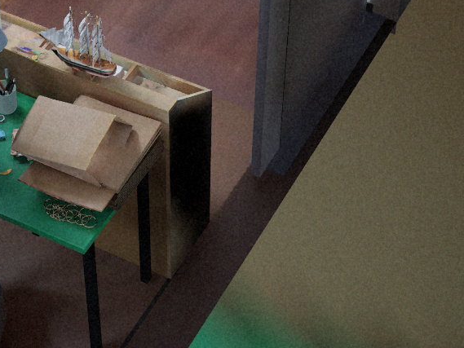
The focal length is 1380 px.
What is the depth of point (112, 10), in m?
6.178
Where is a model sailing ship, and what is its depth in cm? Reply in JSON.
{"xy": [68, 56], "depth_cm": 458.7}
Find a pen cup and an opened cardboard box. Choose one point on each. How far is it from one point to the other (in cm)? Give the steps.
Pen cup: at (1, 101), depth: about 469.6 cm
Opened cardboard box: at (64, 123), depth: about 440.9 cm
Difference in the image plane: about 25.6 cm
Depth difference = 469.6 - 440.9 = 28.7 cm
Distance = sqrt(difference in the image plane^2 + depth difference^2) = sqrt(25.6^2 + 28.7^2) = 38.5 cm
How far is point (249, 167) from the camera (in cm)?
555.5
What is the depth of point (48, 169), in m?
4.471
